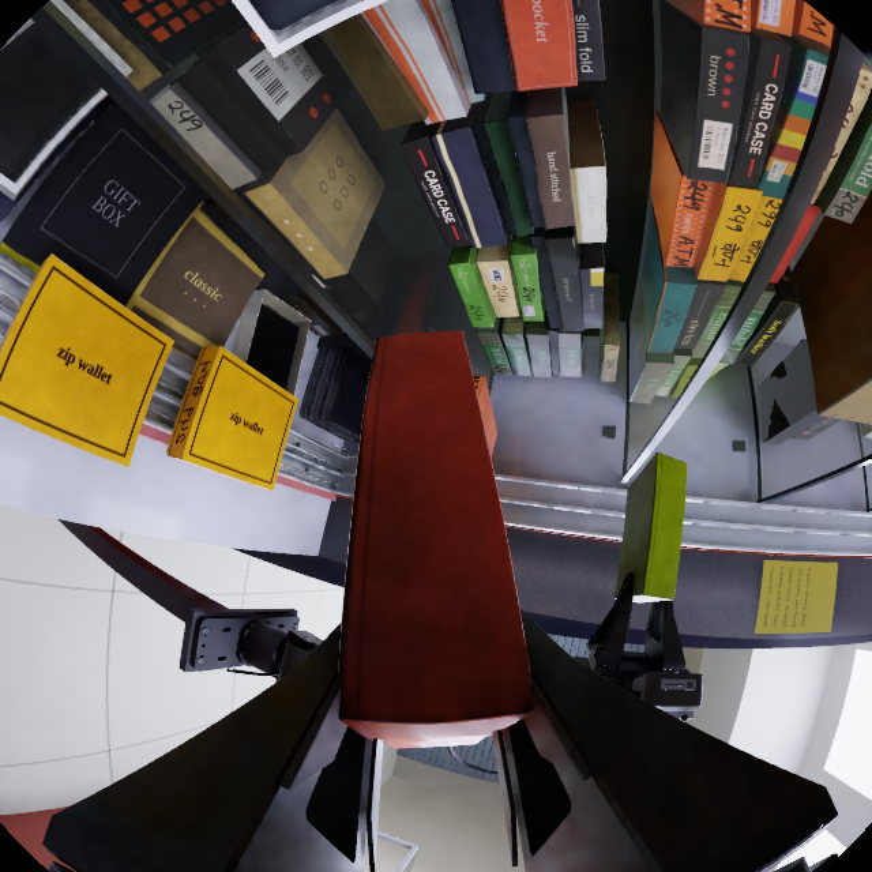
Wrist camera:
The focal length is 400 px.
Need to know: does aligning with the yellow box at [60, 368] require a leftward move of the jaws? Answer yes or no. Yes.
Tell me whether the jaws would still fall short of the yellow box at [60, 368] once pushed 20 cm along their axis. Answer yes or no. No.
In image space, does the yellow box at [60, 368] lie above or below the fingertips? Above.
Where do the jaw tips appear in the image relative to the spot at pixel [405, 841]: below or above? Above.
